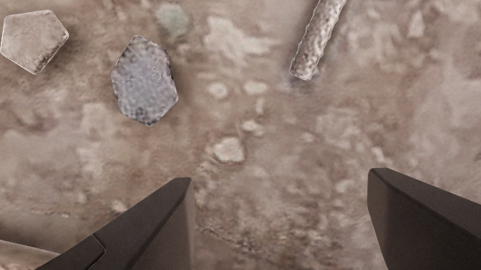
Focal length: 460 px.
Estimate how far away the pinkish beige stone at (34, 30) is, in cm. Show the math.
Physical span ≈ 2.3 cm
Opposite edges: (10, 60), (51, 10)
Span in the image = √((51 - 10)² + (60 - 10)²) = 65 px
Distance = focal length · physical span / span in the image = 460 · 2.3 / 65 = 16.3 cm
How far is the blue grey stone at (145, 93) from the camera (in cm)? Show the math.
Physical span ≈ 3.3 cm
Opposite edges: (132, 38), (153, 124)
Span in the image = √((153 - 132)² + (124 - 38)²) = 89 px
Distance = focal length · physical span / span in the image = 460 · 3.3 / 89 = 17.1 cm
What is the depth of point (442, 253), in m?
0.075
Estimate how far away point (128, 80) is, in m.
0.171
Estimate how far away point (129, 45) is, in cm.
17.1
